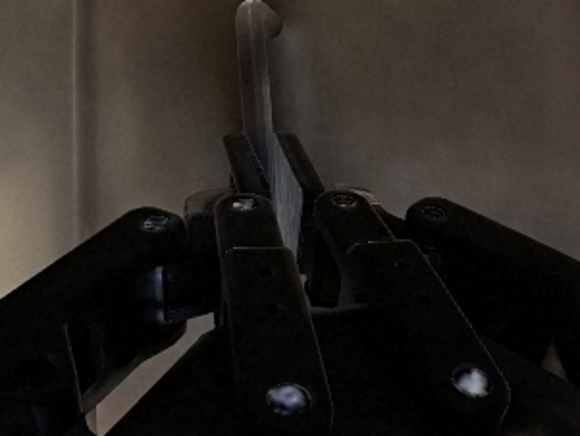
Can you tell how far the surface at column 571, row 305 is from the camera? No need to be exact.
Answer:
11 centimetres
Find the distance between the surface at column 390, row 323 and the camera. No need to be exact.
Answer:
10 centimetres
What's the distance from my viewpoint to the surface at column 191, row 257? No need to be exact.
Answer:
12 centimetres
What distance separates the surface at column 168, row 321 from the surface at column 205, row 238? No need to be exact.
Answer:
2 centimetres
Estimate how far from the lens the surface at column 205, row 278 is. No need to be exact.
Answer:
12 centimetres
